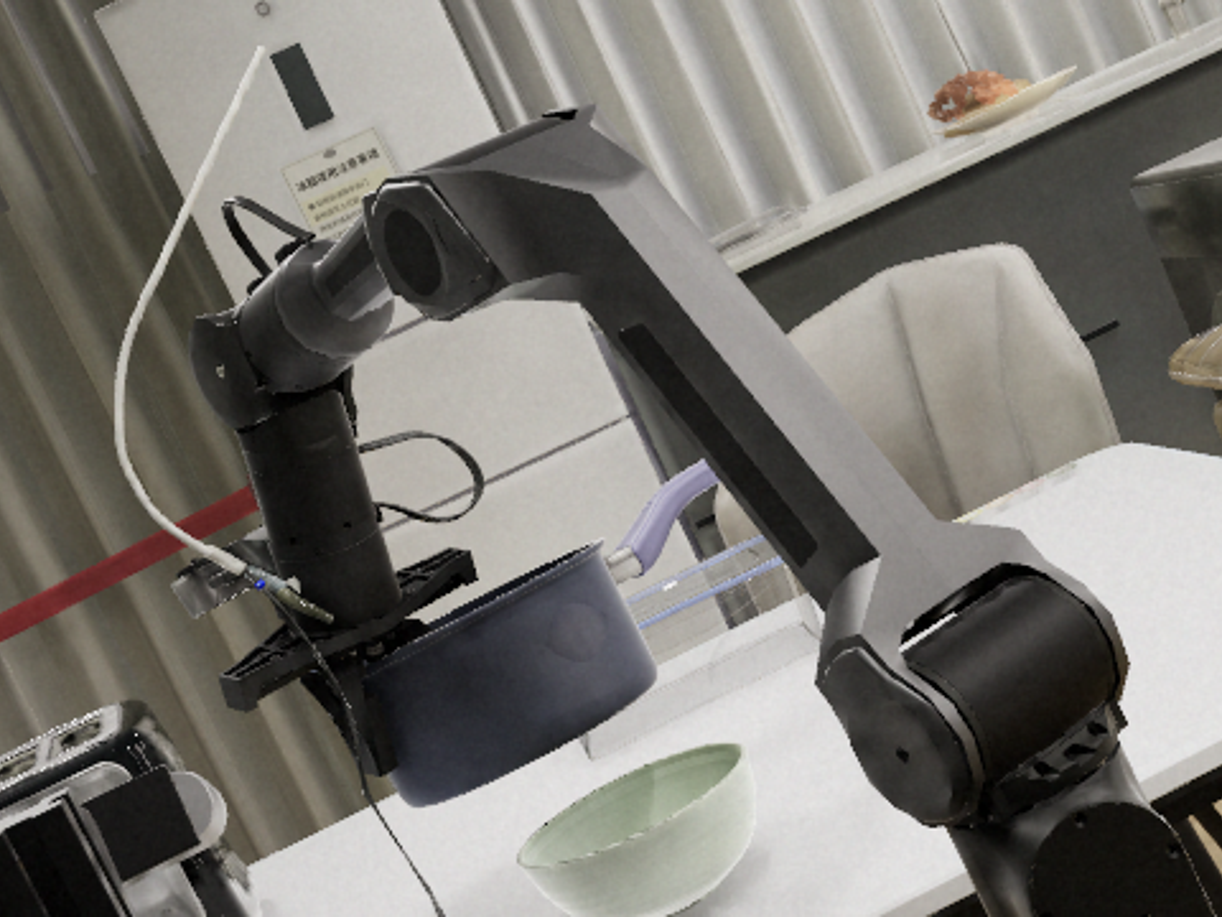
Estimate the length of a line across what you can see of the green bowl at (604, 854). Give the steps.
Physical size: about 11.8 cm
Edges: (546, 896), (756, 791)
Apparent size = sqrt((756 - 546)^2 + (896 - 791)^2) = 235 px
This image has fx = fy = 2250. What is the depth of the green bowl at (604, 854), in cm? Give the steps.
Distance from the camera = focal length * physical size / apparent size = 2250 * 11.8 / 235 = 113.0 cm
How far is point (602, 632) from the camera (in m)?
1.198
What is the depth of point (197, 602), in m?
1.178
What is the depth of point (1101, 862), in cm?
78.0
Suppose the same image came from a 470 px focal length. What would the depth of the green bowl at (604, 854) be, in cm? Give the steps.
Distance from the camera = focal length * physical size / apparent size = 470 * 11.8 / 235 = 23.6 cm
